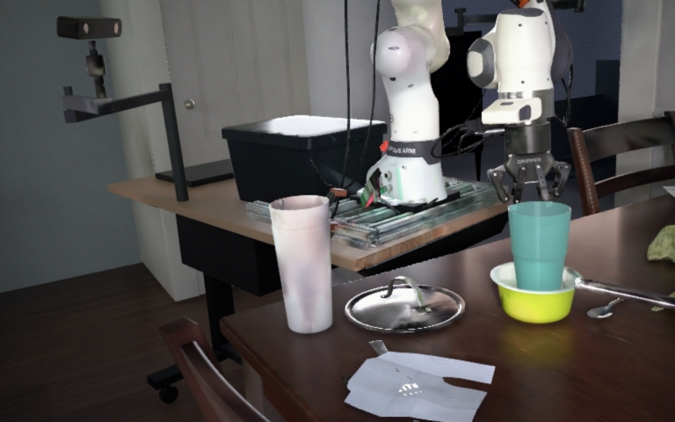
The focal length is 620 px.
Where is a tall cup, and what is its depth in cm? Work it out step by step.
Position in the image: (304, 229)
Edge pixels: (297, 196), (313, 333)
Size in the image = sqrt((313 - 297)^2 + (333 - 196)^2) = 138 px
Physical size: about 21.1 cm
Distance from the camera = focal length * physical size / size in the image = 620 * 21.1 / 138 = 94.8 cm
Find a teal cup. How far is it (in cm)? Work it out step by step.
Position in the image: (535, 255)
Edge pixels: (511, 246), (567, 246)
Size in the image = 567 - 511 = 56 px
Physical size: about 7.8 cm
Distance from the camera = focal length * physical size / size in the image = 620 * 7.8 / 56 = 86.4 cm
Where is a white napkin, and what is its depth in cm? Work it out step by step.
Position in the image: (450, 405)
Edge pixels: (349, 380), (486, 392)
Size in the image = sqrt((486 - 349)^2 + (392 - 380)^2) = 138 px
Physical size: about 16.8 cm
Distance from the camera = focal length * physical size / size in the image = 620 * 16.8 / 138 = 75.5 cm
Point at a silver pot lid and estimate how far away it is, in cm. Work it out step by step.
Position in the image: (410, 312)
Edge pixels: (345, 305), (465, 305)
Size in the image = 465 - 345 = 120 px
Physical size: about 19.4 cm
Distance from the camera = focal length * physical size / size in the image = 620 * 19.4 / 120 = 100.2 cm
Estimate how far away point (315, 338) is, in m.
0.918
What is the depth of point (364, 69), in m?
2.891
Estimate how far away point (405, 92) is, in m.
1.331
